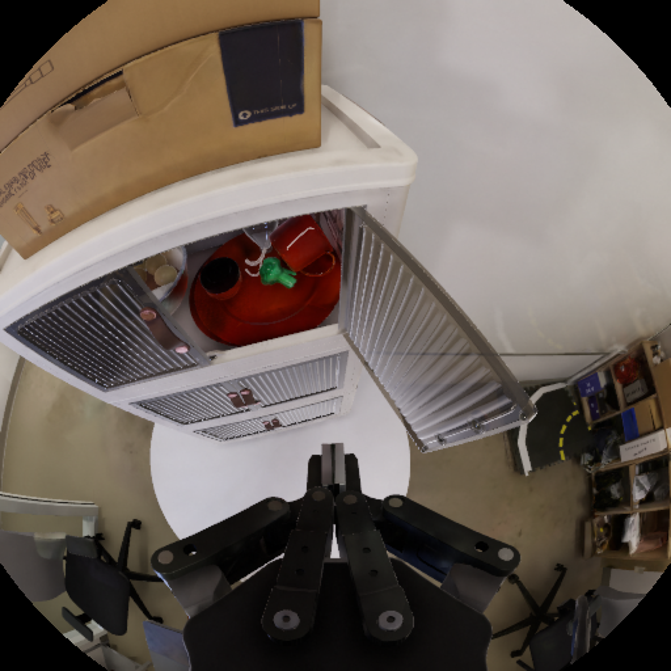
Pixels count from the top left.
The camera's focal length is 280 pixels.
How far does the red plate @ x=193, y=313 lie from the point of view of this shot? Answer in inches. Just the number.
16.3
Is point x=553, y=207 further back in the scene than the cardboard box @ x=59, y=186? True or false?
True
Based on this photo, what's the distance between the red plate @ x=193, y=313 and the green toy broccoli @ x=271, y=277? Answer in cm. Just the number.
14.5
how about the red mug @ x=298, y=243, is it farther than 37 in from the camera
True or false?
False
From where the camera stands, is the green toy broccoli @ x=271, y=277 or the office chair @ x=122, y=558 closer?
green toy broccoli
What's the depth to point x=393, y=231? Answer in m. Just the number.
0.230
